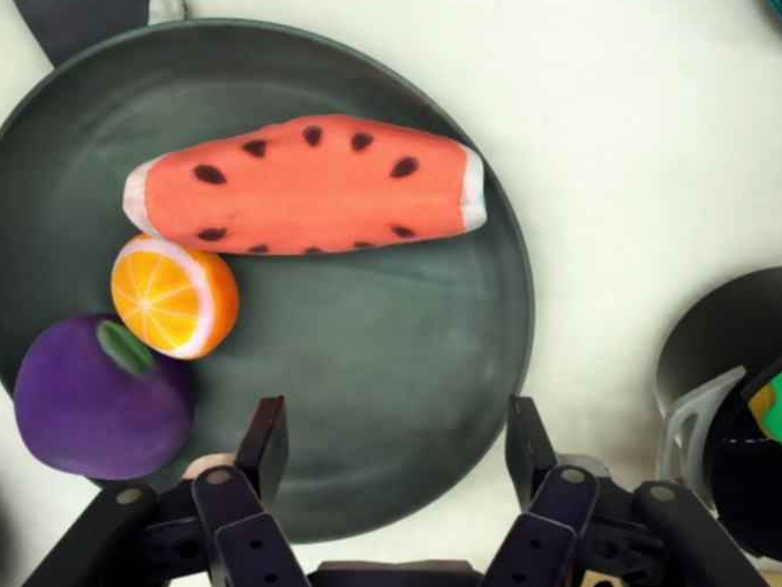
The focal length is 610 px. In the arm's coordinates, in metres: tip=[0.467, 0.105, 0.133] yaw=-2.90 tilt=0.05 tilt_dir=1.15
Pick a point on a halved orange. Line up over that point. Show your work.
Halved orange: pixel (179, 316)
Spot straight below the gripper: (406, 288)
Gap right in the picture ≈ -0.094 m
Gap up in the picture ≈ 0.003 m
Picture right, in the arm's axes = (cos(yaw), sin(yaw)) = (cos(-2.90), sin(-2.90)) = (-0.971, -0.239)
Picture up, in the arm's axes = (-sin(yaw), cos(yaw)) = (0.239, -0.971)
Move = gap right × picture right + gap up × picture up = -0.094 × (-0.971, -0.239) + 0.003 × (0.239, -0.971) = (0.092, 0.020) m
New position = tip + move = (0.467, 0.105) + (0.092, 0.020) = (0.559, 0.125) m
Distance to move = √(0.092² + 0.020²) = 0.094 m
Already lined up (within 0.02 m)? 0.094 ≥ 0.02, so no
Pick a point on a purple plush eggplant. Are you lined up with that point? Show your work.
Purple plush eggplant: pixel (102, 382)
Spot straight below the gripper: (406, 288)
Gap right in the picture ≈ -0.127 m
Gap up in the picture ≈ -0.023 m
Picture right, in the arm's axes = (cos(yaw), sin(yaw)) = (cos(-2.90), sin(-2.90)) = (-0.971, -0.239)
Picture up, in the arm's axes = (-sin(yaw), cos(yaw)) = (0.239, -0.971)
Move = gap right × picture right + gap up × picture up = -0.127 × (-0.971, -0.239) + (-0.023) × (0.239, -0.971) = (0.118, 0.053) m
New position = tip + move = (0.467, 0.105) + (0.118, 0.053) = (0.585, 0.158) m
Distance to move = √(0.118² + 0.053²) = 0.129 m
Lined up (within 0.02 m)? 0.129 ≥ 0.02, so no
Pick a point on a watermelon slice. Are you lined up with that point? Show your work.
Watermelon slice: pixel (326, 177)
Spot straight below the gripper: (406, 288)
Gap right in the picture ≈ -0.029 m
Gap up in the picture ≈ 0.062 m
Picture right, in the arm's axes = (cos(yaw), sin(yaw)) = (cos(-2.90), sin(-2.90)) = (-0.971, -0.239)
Picture up, in the arm's axes = (-sin(yaw), cos(yaw)) = (0.239, -0.971)
Move = gap right × picture right + gap up × picture up = -0.029 × (-0.971, -0.239) + 0.062 × (0.239, -0.971) = (0.043, -0.053) m
New position = tip + move = (0.467, 0.105) + (0.043, -0.053) = (0.510, 0.052) m
Distance to move = √(0.043² + (-0.053)²) = 0.068 m
Lined up (within 0.02 m)? 0.068 ≥ 0.02, so no
